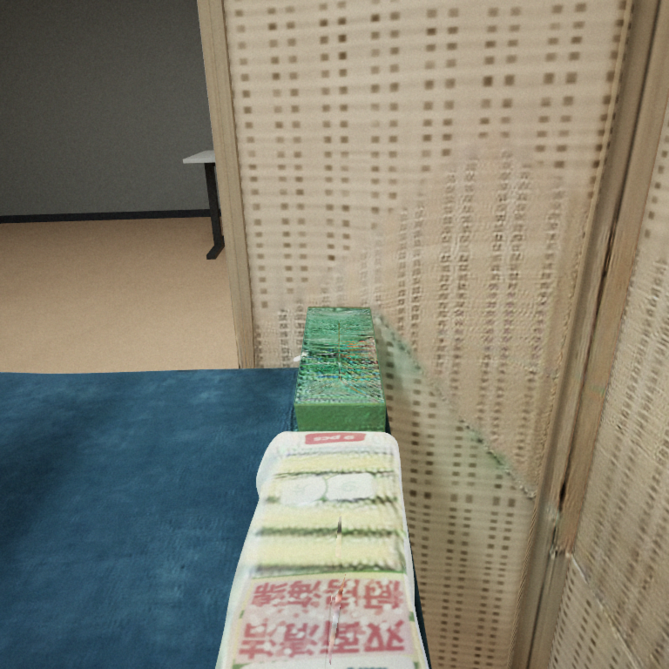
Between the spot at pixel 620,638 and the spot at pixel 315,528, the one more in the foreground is the spot at pixel 315,528.
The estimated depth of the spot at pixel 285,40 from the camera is 0.602 m.
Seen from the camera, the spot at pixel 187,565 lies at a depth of 0.413 m.
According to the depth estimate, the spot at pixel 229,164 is 0.668 m from the camera.
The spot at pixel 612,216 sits 0.600 m from the camera.
